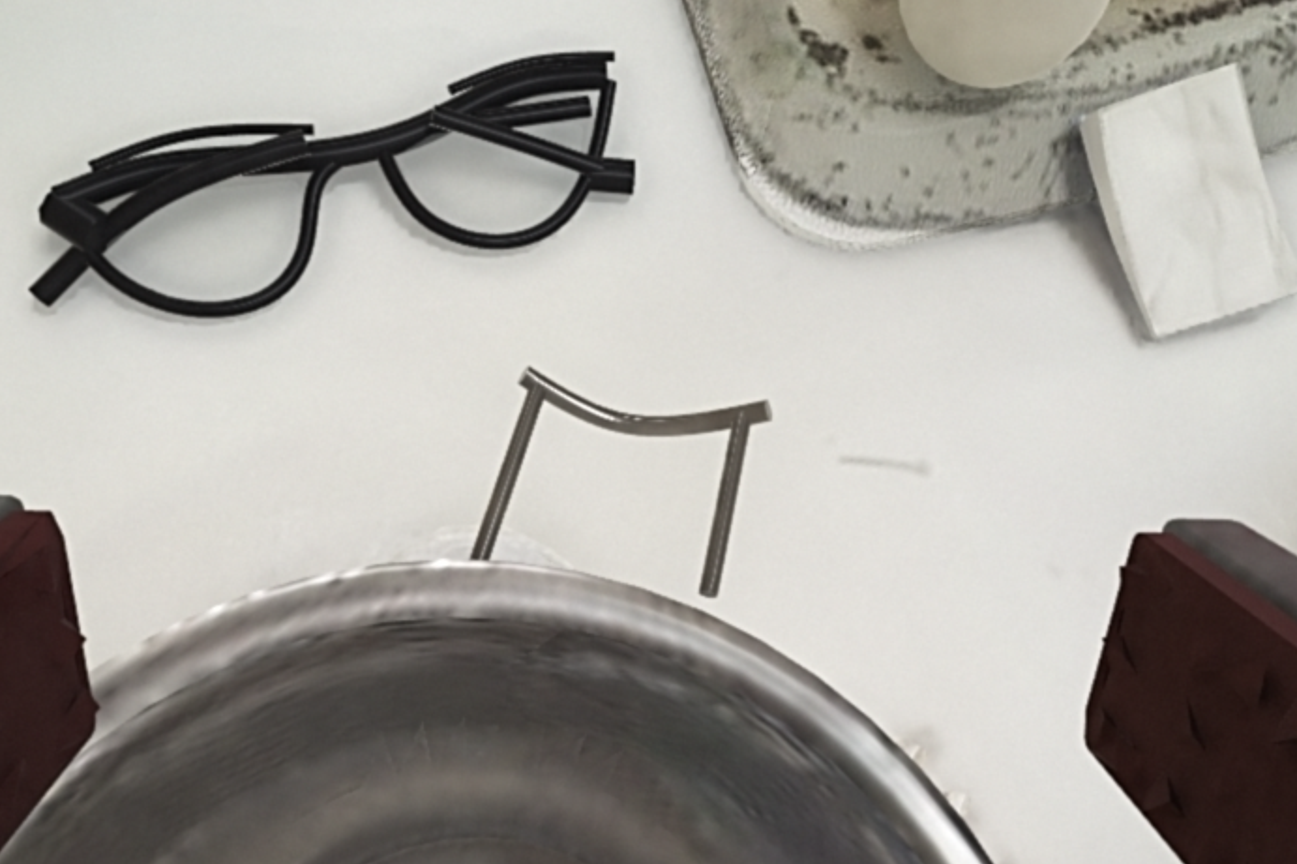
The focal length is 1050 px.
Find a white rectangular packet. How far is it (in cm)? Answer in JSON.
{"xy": [1155, 156], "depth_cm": 25.8}
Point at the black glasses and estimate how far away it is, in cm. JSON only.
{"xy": [491, 147], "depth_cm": 25.3}
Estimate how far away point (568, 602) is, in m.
0.110
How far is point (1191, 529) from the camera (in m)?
0.068
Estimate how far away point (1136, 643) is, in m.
0.069
